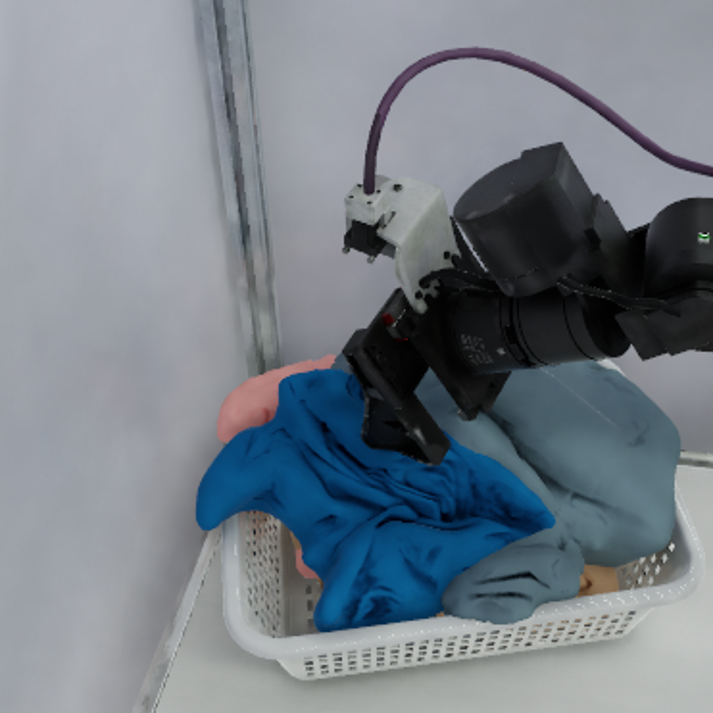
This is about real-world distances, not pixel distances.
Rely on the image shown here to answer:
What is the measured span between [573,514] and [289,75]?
0.416 meters

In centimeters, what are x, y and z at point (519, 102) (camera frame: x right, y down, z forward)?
(13.3, -20.6, 74.6)

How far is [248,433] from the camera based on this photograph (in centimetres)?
71.6

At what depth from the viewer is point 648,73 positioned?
70.8 centimetres

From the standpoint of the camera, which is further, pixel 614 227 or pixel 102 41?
pixel 102 41

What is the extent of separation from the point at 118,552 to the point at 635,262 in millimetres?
429

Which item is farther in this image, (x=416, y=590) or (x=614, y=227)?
(x=416, y=590)

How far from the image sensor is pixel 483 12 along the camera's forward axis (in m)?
0.702

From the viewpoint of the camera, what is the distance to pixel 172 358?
2.531 feet

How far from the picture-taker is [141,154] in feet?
2.164

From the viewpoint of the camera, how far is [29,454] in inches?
22.16

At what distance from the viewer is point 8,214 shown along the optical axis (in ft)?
1.655

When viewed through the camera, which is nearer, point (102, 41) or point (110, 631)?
point (102, 41)

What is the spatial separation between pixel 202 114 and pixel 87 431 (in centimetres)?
28.4

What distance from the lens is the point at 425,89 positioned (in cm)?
75.4

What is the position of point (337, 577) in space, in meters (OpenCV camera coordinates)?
(-0.012, 0.147, 0.645)

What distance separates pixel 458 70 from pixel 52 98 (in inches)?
13.17
